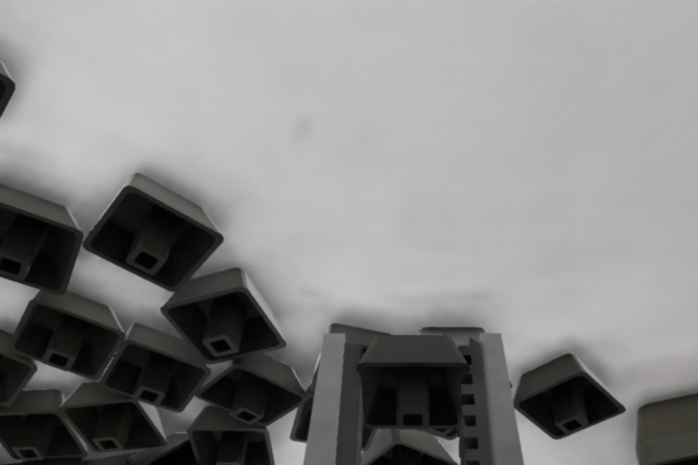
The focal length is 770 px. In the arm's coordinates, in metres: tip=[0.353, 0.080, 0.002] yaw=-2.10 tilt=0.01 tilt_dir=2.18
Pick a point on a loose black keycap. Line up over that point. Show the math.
Loose black keycap: at (140, 420)
Spot straight below the gripper: (412, 277)
Error right in the picture ≈ -0.063 m
Error up in the picture ≈ -0.045 m
Picture right, in the arm's axes = (cos(yaw), sin(yaw)) = (cos(-2.10), sin(-2.10)) = (-0.505, -0.863)
Picture up, in the arm's axes = (-sin(yaw), cos(yaw)) = (0.863, -0.505)
Move = error right × picture right + error up × picture up = -0.063 × (-0.505, -0.863) + (-0.045) × (0.863, -0.505) = (-0.007, 0.077) m
New position = tip + move = (0.353, 0.080) + (-0.007, 0.077) = (0.346, 0.157) m
Length of the move = √((-0.007)² + 0.077²) = 0.077 m
Lined up to begin with (within 0.02 m)? 0.077 ≥ 0.02, so no
